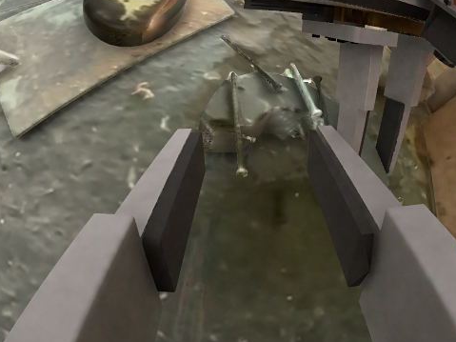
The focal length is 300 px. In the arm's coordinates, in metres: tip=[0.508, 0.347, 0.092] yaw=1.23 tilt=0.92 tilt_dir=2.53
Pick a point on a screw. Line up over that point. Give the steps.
Screw: at (239, 172)
Spot straight below the gripper: (204, 213)
Offset right in the picture ≈ 0.007 m
Offset up in the picture ≈ 0.008 m
Picture right, in the arm's axes = (cos(yaw), sin(yaw)) = (cos(1.23), sin(1.23)) = (0.334, 0.942)
Picture up, in the arm's axes = (-sin(yaw), cos(yaw)) = (-0.942, 0.334)
Move = offset right × picture right + offset up × picture up = 0.007 × (0.334, 0.942) + 0.008 × (-0.942, 0.334) = (-0.005, 0.009) m
Target = tip + move = (0.508, 0.347) + (-0.005, 0.009) = (0.503, 0.356) m
Length of the move = √((-0.005)² + 0.009²) = 0.010 m
Already lined up (within 0.02 m)? 0.010 < 0.02, so yes
